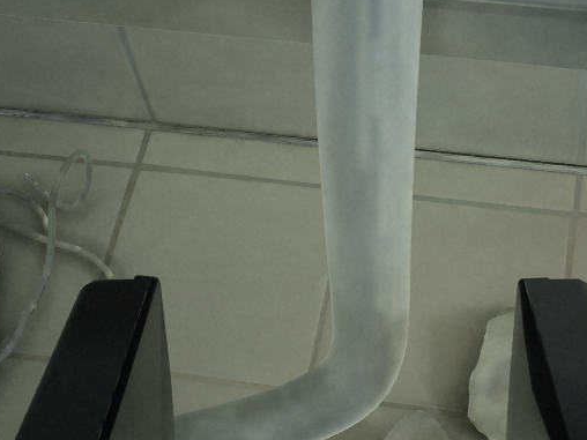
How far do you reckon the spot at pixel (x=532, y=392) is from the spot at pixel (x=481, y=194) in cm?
53.5 centimeters.
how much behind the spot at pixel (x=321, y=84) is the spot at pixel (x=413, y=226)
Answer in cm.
53.6 centimeters.
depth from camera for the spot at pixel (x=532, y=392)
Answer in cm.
9.7 centimeters.
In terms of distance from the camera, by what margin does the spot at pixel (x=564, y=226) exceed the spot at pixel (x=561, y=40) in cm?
52.1 centimeters.
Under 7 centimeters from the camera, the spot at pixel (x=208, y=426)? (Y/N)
N.
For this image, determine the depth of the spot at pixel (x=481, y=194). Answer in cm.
62.6 centimeters.
